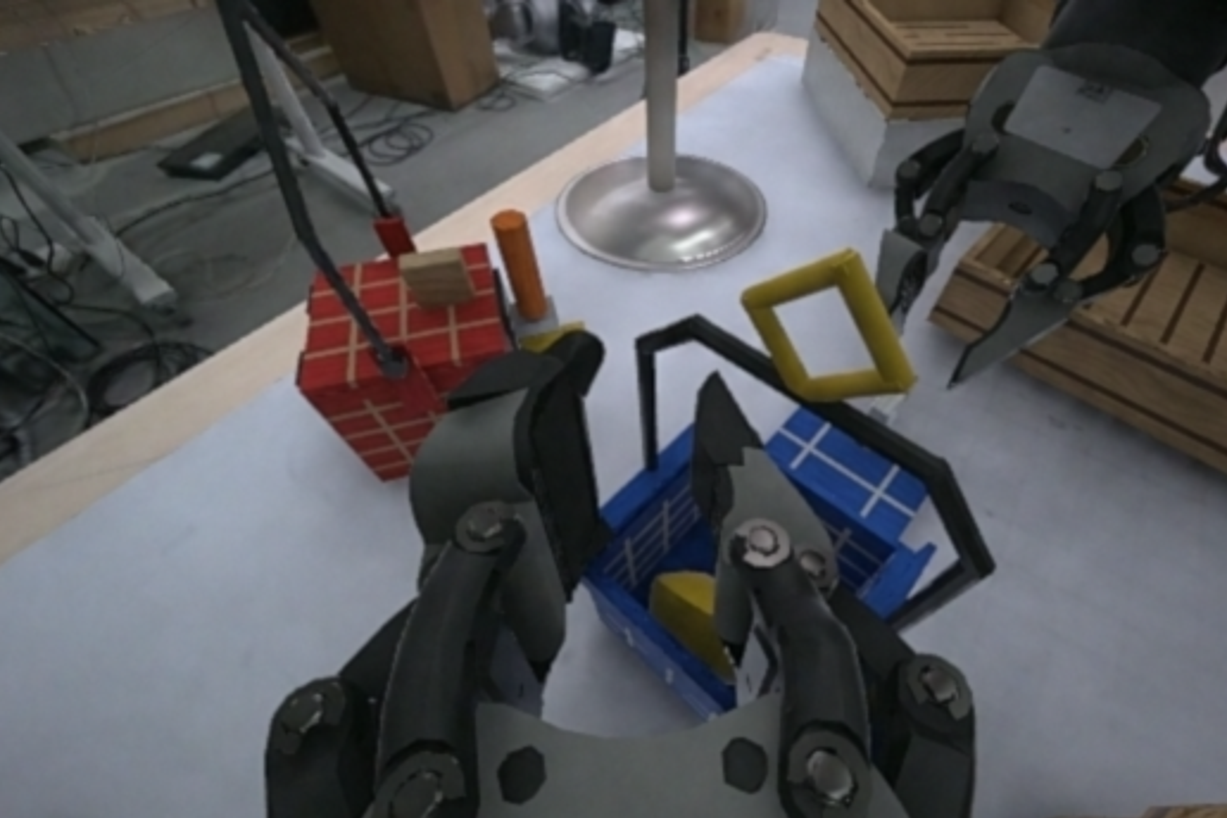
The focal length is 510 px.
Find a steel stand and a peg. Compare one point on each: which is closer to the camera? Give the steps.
Steel stand: pixel (605, 215), depth ≈ 33.6 cm
Peg: pixel (529, 274), depth ≈ 20.0 cm
Compare the depths: 20.0 < 33.6
Closer: peg
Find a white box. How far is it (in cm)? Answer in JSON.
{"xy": [859, 141], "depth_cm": 38.2}
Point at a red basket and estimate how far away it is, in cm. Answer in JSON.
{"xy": [372, 348], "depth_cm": 16.7}
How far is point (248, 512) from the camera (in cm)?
21.9
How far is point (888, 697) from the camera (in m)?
0.075
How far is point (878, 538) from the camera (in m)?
0.152
